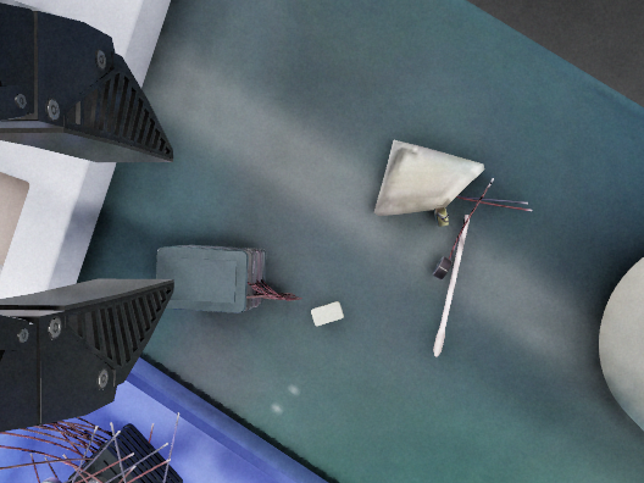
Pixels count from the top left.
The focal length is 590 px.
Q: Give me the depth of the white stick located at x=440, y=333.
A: 248 millimetres, roughly.
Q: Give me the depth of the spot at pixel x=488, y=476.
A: 251 millimetres, roughly.
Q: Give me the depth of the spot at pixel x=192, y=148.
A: 263 millimetres, roughly.
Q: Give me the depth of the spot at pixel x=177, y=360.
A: 267 millimetres, roughly.
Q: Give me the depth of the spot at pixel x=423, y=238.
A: 251 millimetres, roughly.
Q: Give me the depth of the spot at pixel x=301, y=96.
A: 256 millimetres, roughly.
